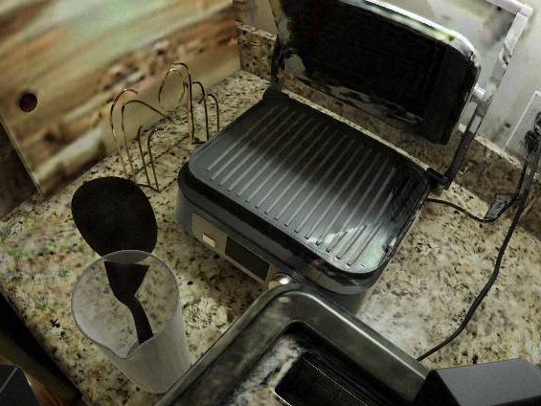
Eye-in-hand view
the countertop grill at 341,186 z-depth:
20.6 inches
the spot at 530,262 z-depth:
22.8 inches
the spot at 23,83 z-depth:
18.5 inches
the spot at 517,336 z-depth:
19.5 inches
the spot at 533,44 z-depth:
18.3 inches
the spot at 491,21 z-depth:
19.2 inches
